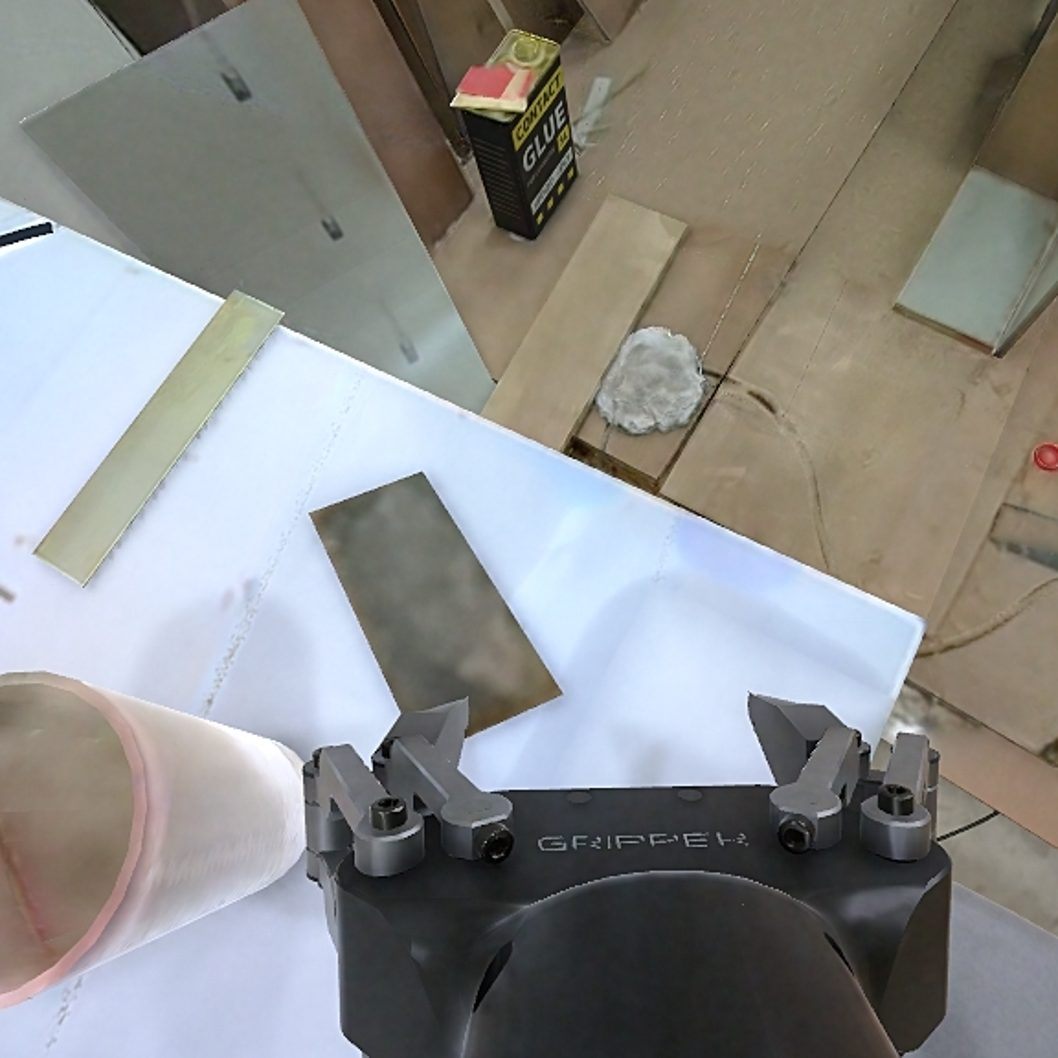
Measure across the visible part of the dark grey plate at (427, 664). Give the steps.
Actual size ≈ 11.2 cm
Edges: (382, 486), (492, 725)
Size in pixels = √((492 - 382)² + (725 - 486)²) = 263 px
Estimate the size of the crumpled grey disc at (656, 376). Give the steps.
Actual size ≈ 15.7 cm
Edges: (600, 385), (701, 370)
Size in pixels = √((701 - 600)² + (385 - 370)²) = 102 px
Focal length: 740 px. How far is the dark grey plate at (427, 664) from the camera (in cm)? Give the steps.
Distance from the camera = focal length · actual size / size in pixels = 740 · 11.2 / 263 = 31.5 cm
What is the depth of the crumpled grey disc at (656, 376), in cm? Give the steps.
Distance from the camera = focal length · actual size / size in pixels = 740 · 15.7 / 102 = 113.9 cm
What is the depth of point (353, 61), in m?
1.020
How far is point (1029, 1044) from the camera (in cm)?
67.6
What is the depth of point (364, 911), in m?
0.103
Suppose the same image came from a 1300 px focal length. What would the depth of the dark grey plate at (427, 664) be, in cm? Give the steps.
Distance from the camera = focal length · actual size / size in pixels = 1300 · 11.2 / 263 = 55.4 cm
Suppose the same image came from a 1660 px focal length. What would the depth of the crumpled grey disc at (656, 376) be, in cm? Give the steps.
Distance from the camera = focal length · actual size / size in pixels = 1660 · 15.7 / 102 = 255.5 cm
